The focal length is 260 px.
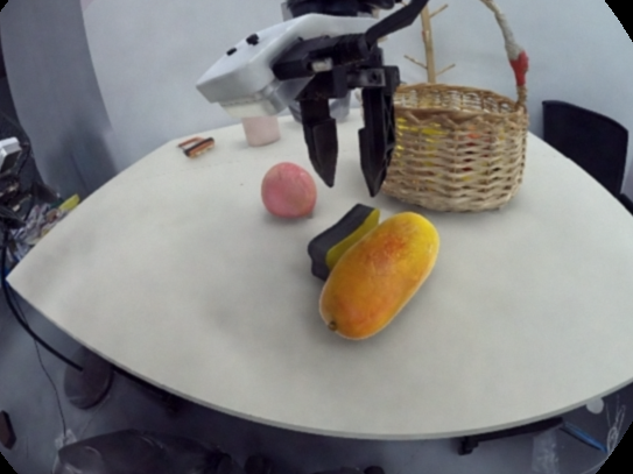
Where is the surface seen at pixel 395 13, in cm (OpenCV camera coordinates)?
(2.8, -7.7, 6.3)

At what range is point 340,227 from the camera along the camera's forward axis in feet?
0.65

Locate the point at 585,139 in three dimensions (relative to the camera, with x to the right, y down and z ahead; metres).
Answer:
(0.915, -0.319, 0.492)

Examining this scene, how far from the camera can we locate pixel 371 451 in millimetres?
612

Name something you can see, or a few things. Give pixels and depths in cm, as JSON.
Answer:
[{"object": "wicker basket", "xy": [498, 197], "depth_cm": 22.1}, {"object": "pink peach", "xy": [283, 183], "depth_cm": 24.6}, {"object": "wooden mug tree", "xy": [431, 63], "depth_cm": 51.6}]

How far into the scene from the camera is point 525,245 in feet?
0.62

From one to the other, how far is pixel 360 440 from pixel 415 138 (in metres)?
0.86

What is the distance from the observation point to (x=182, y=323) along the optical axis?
0.18m

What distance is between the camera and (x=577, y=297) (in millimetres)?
131

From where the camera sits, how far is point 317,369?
14.2cm

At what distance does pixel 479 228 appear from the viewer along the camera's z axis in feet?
0.71

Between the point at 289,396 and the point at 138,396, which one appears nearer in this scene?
the point at 289,396

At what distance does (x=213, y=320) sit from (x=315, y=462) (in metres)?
0.78

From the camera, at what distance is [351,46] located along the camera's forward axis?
67mm

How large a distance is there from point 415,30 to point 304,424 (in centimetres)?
85.2

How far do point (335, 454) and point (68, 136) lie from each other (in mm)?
2006

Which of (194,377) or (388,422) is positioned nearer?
(388,422)

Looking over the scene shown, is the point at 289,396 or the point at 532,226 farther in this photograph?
the point at 532,226
